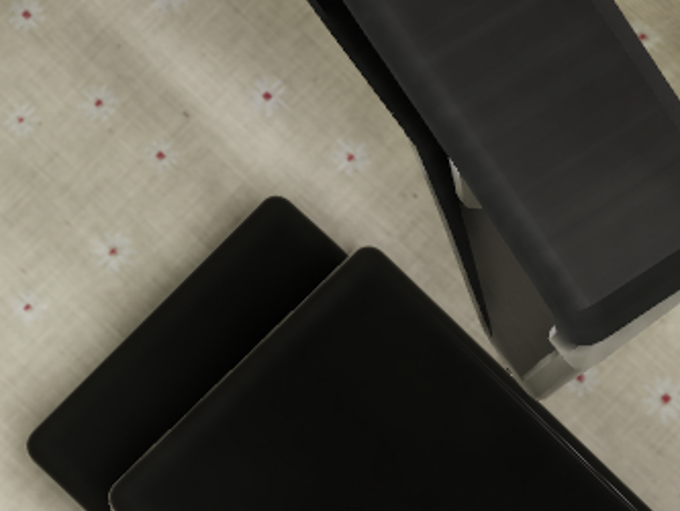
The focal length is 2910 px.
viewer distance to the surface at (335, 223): 59.5 centimeters
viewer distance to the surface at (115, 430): 57.1 centimeters
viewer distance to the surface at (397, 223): 59.6 centimeters
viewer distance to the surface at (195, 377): 57.5 centimeters
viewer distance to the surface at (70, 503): 57.7 centimeters
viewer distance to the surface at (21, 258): 59.0 centimeters
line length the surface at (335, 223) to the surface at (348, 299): 3.0 centimeters
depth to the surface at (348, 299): 56.9 centimeters
